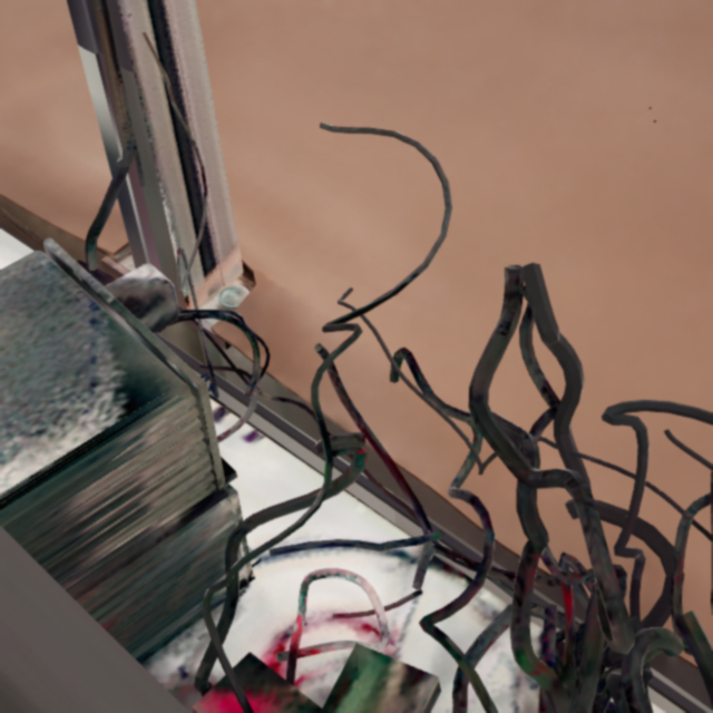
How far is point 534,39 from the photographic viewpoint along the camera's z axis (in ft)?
2.546

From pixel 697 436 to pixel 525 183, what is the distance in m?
0.190

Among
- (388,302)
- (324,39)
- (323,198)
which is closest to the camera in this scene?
(388,302)

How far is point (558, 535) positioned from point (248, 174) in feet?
0.940

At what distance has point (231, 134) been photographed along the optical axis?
730 millimetres

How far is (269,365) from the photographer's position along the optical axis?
1.904ft

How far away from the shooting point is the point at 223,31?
0.809 metres

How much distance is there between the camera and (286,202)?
679 millimetres

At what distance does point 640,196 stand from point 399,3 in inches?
9.43

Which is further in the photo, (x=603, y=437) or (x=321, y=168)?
(x=321, y=168)

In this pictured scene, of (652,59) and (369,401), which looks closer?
(369,401)

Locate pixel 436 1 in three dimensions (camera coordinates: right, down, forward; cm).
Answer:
(5.1, -22.6, 81.5)

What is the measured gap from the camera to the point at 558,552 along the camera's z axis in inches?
20.21

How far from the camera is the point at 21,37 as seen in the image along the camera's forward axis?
822 mm

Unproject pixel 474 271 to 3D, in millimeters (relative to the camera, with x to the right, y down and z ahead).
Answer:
(58, -42, 634)

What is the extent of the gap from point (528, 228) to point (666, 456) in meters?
0.160

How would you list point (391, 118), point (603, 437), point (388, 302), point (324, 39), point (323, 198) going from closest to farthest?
point (603, 437) → point (388, 302) → point (323, 198) → point (391, 118) → point (324, 39)

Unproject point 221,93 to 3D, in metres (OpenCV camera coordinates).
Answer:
(-0.080, -0.156, 0.761)

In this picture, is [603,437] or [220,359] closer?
[603,437]

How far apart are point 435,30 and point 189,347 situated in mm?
272

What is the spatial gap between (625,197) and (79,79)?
13.42 inches

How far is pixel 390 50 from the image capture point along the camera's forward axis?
779 mm

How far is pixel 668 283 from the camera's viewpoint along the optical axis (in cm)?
61.8
